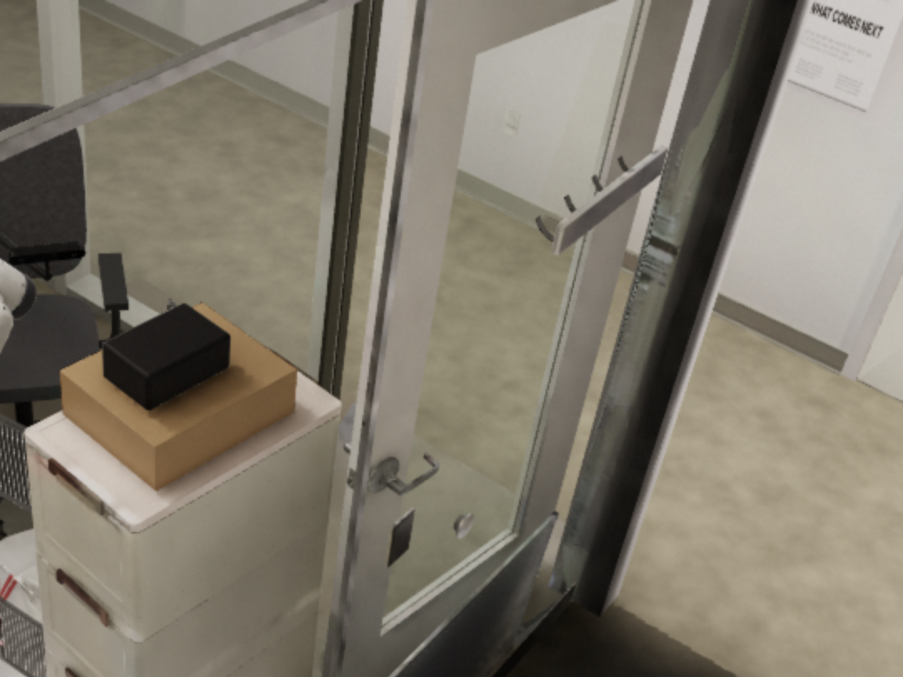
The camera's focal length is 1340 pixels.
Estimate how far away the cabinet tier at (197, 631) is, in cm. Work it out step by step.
Actual span ≈ 50.0 cm
Endpoints: (46, 649), (305, 620)
Span in the image = √((305 - 46)² + (649 - 620)²) = 261 px
Distance = focal length · actual span / span in the image = 1340 · 50.0 / 261 = 256.7 cm
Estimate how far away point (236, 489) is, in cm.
226.7
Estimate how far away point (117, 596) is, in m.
2.260
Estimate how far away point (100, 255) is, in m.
4.100
